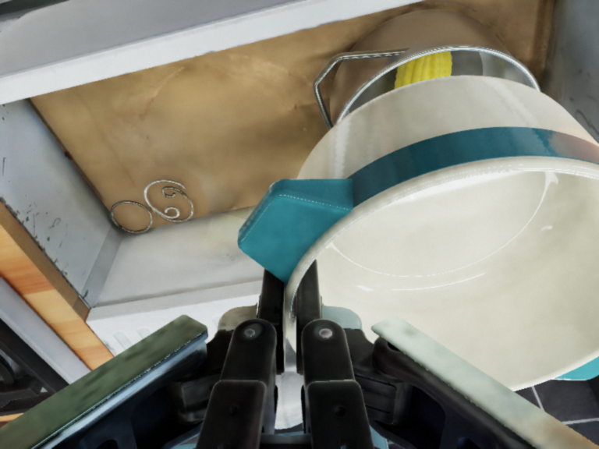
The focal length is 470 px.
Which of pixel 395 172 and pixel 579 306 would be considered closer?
pixel 395 172

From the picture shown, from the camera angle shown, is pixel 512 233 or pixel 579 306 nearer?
pixel 579 306

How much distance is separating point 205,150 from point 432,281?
0.186m

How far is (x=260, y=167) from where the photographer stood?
347mm

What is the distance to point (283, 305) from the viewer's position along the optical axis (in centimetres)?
14.0

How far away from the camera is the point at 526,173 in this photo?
7.37 inches

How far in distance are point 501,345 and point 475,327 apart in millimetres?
14

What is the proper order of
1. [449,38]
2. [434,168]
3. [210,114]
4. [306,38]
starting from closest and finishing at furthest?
[434,168]
[449,38]
[306,38]
[210,114]

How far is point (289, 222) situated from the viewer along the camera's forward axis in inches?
5.16

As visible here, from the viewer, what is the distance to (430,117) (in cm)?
13.9

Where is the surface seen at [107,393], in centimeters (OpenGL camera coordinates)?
(-4.2, -3.7, -10.2)

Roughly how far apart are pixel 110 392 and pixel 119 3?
0.259 metres

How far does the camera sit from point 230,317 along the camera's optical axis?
5.49 inches

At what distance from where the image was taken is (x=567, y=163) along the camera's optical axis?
11.6 centimetres

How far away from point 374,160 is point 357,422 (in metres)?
0.073

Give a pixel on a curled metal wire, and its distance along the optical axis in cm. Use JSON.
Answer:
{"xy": [164, 217], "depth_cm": 37.4}

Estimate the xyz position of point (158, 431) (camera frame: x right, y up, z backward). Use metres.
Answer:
(-0.037, -0.055, -0.124)

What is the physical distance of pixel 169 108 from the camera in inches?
12.21
